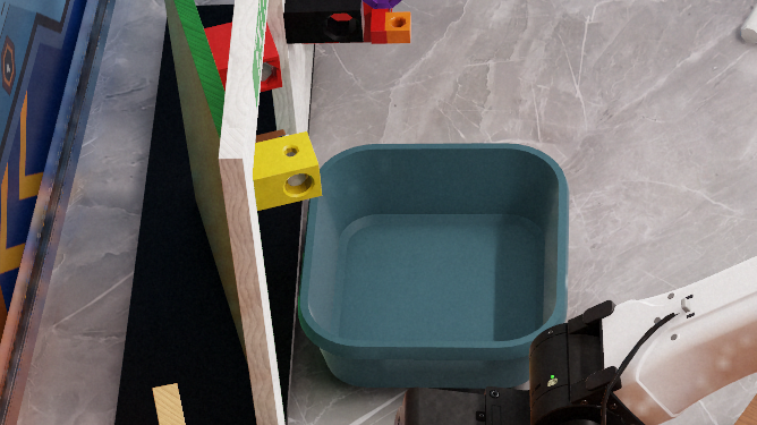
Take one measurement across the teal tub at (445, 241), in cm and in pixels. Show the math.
True span ≈ 19.9 cm
Edge pixels: (302, 263), (568, 266)
Span in pixels = sqrt((568 - 302)^2 + (266 - 263)^2) = 266 px
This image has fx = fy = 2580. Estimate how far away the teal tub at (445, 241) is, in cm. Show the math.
Depth = focal length * true span / span in pixels = 2580 * 19.9 / 266 = 193.0 cm
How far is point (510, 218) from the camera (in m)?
2.046
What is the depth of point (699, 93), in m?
2.121
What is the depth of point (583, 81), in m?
2.146
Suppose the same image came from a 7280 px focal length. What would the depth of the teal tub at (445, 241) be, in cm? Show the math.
Depth = focal length * true span / span in pixels = 7280 * 19.9 / 266 = 544.6 cm
